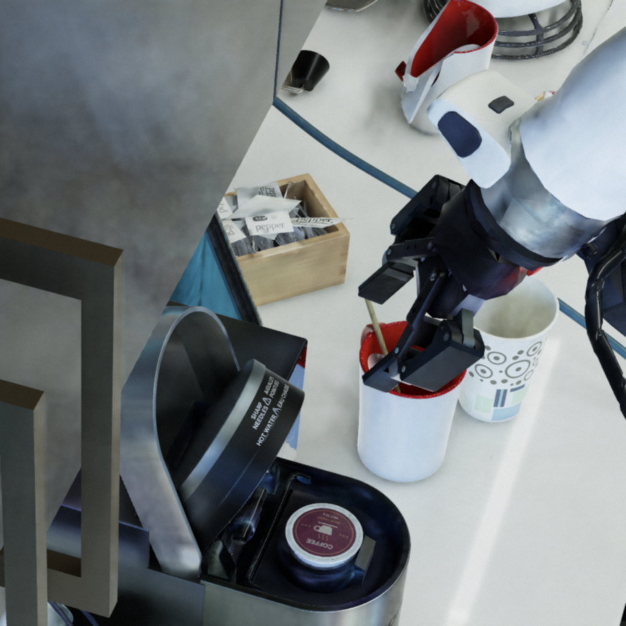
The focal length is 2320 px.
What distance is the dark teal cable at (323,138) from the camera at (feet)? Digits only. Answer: 6.6
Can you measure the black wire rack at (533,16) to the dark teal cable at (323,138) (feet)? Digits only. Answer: 1.5
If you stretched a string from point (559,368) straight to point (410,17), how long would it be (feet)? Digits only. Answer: 1.7
